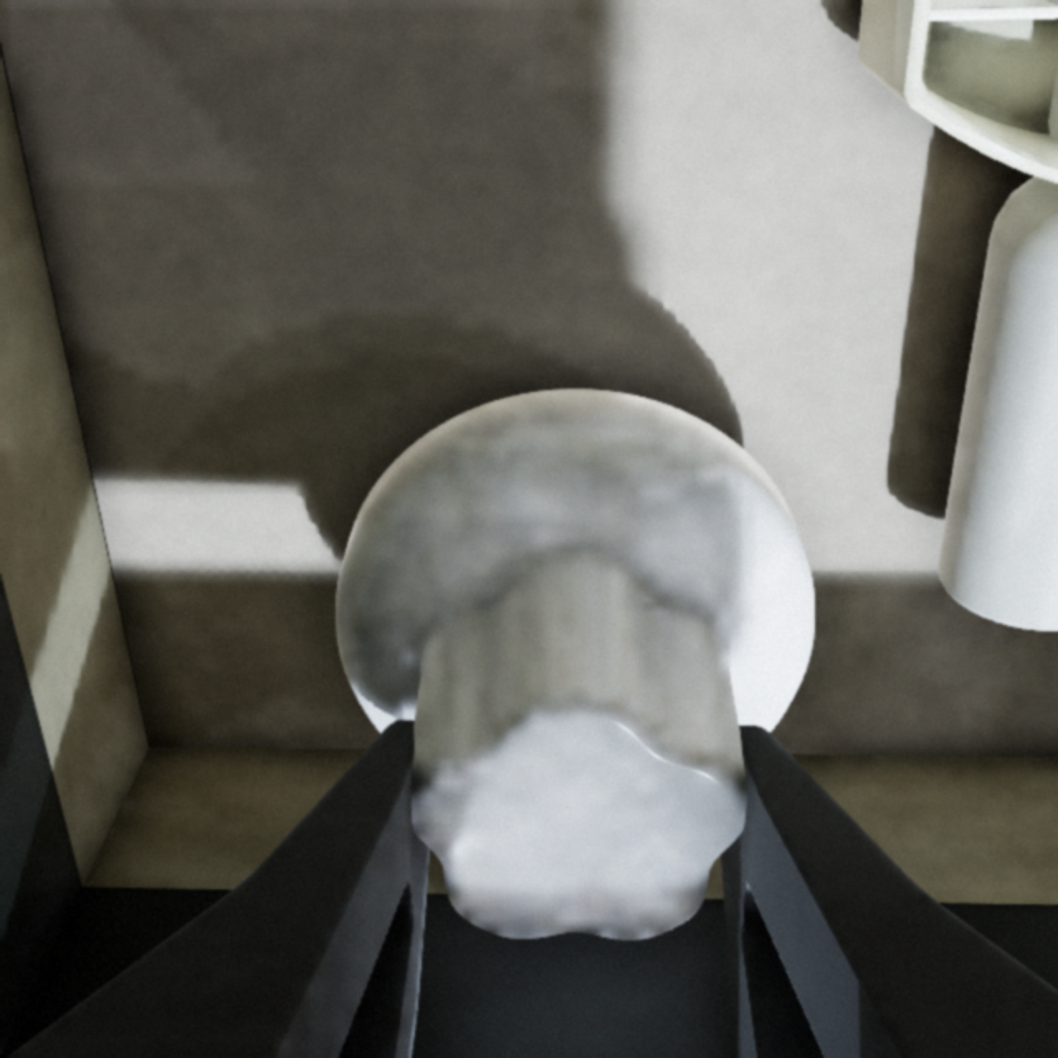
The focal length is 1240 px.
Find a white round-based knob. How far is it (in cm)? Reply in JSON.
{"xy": [648, 605], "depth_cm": 11.4}
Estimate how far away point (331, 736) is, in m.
0.17
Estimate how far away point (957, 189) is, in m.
0.13
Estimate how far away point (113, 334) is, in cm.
13.9
